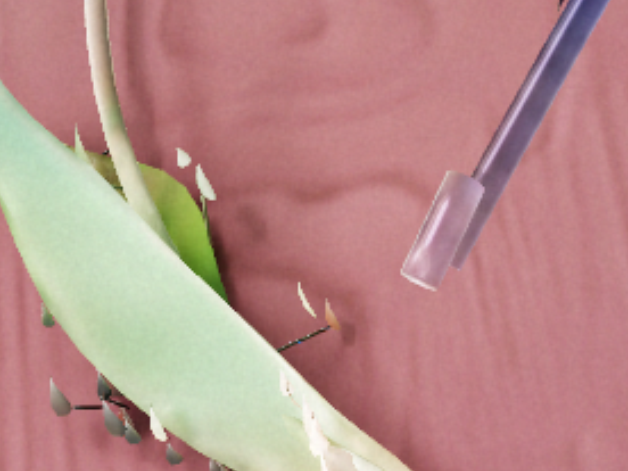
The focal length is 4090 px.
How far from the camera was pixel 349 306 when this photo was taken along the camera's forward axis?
2.269ft

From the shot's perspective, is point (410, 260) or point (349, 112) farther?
point (349, 112)

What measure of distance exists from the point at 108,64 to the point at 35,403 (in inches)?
2.61

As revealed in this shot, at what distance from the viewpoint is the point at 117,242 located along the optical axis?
0.70m

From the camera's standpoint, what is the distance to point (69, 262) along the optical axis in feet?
2.32

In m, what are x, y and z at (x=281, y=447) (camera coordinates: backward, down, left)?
(-0.675, 0.035, 0.005)

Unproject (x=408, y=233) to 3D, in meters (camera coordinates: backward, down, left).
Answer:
(-0.694, 0.000, -0.016)

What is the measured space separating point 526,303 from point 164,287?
0.07 m

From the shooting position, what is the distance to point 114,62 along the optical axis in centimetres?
76.7

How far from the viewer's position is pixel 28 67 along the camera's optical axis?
781mm

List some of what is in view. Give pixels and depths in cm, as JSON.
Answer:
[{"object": "slender purple-blue rod", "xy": [533, 98], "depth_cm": 52.7}]

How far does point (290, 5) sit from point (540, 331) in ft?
0.36

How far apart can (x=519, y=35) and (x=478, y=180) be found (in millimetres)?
185

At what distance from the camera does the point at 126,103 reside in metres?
0.76

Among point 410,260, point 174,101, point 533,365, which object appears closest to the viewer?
point 410,260

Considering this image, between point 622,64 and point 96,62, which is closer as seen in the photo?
point 622,64

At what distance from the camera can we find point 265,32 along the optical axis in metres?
0.75

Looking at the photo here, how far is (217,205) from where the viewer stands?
0.73m
